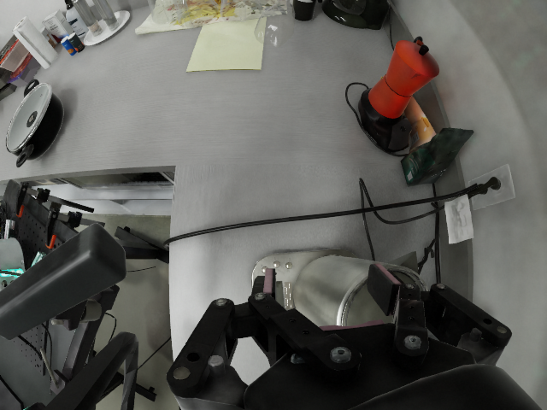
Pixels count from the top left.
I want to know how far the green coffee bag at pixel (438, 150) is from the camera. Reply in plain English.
Estimated at 41cm.
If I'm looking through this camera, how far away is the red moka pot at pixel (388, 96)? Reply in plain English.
I'd estimate 45cm.
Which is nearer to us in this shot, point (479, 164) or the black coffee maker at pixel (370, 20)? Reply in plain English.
Point (479, 164) is closest.
